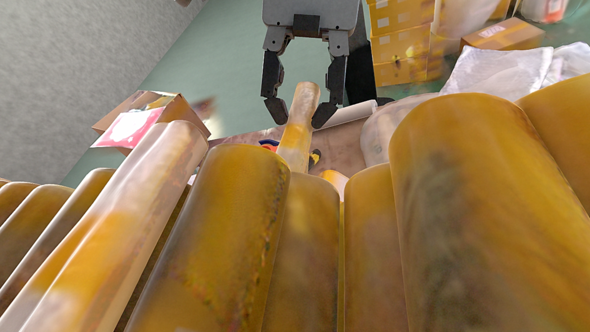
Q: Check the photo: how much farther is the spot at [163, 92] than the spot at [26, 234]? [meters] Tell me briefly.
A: Just about 0.734 meters.
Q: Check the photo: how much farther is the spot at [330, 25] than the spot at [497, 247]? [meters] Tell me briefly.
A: Just about 0.285 meters.
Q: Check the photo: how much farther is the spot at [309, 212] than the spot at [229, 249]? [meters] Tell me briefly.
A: Just about 0.064 meters.
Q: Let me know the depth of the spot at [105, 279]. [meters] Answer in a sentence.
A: The camera is 0.142 meters from the spot at [105, 279].
